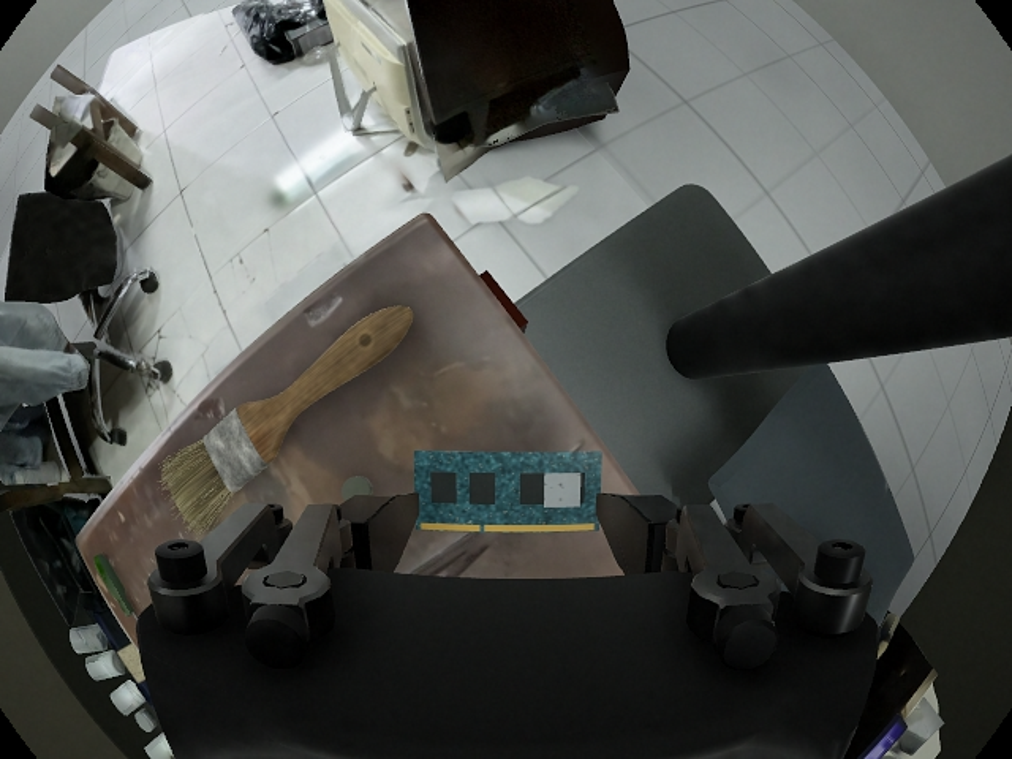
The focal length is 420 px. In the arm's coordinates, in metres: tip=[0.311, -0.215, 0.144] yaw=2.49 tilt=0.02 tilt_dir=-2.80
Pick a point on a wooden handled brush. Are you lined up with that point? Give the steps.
Wooden handled brush: pixel (217, 475)
Going straight down, the gripper lands at: (505, 472)
Gap right in the picture ≈ -0.170 m
Gap up in the picture ≈ -0.009 m
Picture right, in the arm's axes = (cos(yaw), sin(yaw)) = (cos(2.49), sin(2.49)) = (-0.795, 0.606)
Picture up, in the arm's axes = (-sin(yaw), cos(yaw)) = (-0.606, -0.795)
Move = gap right × picture right + gap up × picture up = -0.170 × (-0.795, 0.606) + (-0.009) × (-0.606, -0.795) = (0.141, -0.096) m
New position = tip + move = (0.311, -0.215) + (0.141, -0.096) = (0.452, -0.311) m
Length of the move = √(0.141² + (-0.096)²) = 0.171 m
Lined up (within 0.02 m)? 0.171 ≥ 0.02, so no
